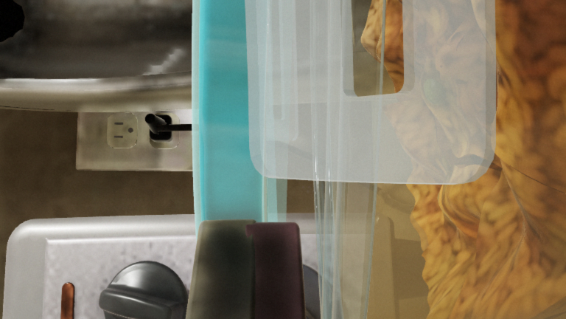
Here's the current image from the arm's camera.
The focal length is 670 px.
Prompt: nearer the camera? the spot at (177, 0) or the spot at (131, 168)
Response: The spot at (177, 0)

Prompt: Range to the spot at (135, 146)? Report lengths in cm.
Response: ~61.2cm

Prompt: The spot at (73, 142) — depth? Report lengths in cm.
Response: ~62.3cm

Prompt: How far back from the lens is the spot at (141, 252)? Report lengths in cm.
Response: ~29.6cm

